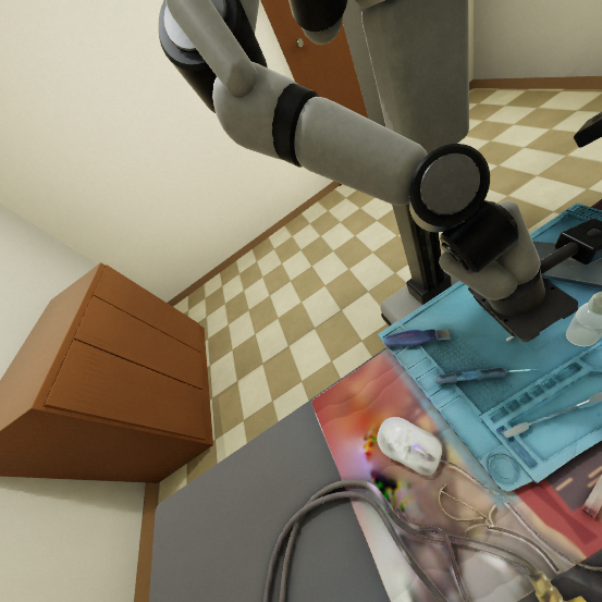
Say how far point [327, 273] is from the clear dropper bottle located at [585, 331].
approx. 167.3 cm
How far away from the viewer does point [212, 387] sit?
approx. 181.7 cm
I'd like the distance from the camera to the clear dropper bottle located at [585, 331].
approx. 25.9 cm
